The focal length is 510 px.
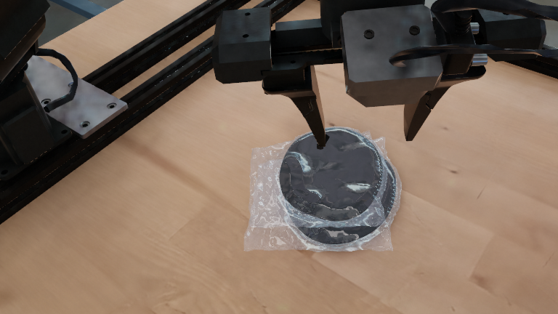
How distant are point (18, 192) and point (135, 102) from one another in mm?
123

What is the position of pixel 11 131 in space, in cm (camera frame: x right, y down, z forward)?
(-19.3, -1.9, 37.3)

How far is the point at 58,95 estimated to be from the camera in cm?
46.6

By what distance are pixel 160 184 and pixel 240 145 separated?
76 millimetres

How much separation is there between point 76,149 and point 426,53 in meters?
0.323

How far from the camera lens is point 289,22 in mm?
297

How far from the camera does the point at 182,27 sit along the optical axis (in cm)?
54.9

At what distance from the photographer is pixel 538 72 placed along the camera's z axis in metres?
0.498

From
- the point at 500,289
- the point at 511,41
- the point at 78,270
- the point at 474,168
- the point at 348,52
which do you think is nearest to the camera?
the point at 348,52

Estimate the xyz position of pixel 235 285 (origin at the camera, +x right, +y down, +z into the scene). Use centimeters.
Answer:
(-3.0, 8.7, 35.1)

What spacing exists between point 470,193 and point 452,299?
9.5 cm

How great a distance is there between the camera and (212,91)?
1.645ft

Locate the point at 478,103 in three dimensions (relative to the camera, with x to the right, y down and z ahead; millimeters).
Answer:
(183, -49, 471)

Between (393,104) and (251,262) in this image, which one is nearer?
(393,104)

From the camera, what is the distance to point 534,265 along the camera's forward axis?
0.351 m

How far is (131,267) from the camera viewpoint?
0.364m

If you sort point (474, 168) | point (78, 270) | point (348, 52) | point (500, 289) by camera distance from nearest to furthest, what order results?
point (348, 52) → point (500, 289) → point (78, 270) → point (474, 168)

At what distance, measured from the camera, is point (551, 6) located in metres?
0.181

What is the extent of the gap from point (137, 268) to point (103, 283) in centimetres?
2.4

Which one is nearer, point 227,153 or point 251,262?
point 251,262

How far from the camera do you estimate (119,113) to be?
451mm

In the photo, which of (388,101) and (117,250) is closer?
(388,101)

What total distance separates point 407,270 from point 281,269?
0.285 ft
